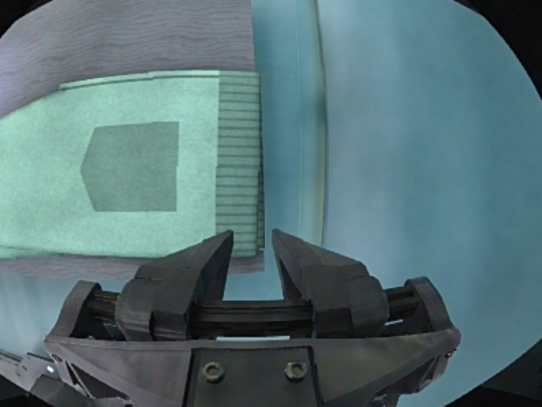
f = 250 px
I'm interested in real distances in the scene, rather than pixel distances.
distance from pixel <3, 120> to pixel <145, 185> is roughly 6.6 in
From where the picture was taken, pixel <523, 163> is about 3.6 in away.
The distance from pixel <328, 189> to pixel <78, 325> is 11.4 in.
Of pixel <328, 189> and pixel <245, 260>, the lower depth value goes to pixel <245, 260>.
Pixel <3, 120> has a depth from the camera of 4.7 in.
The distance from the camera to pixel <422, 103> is 6.7 in.
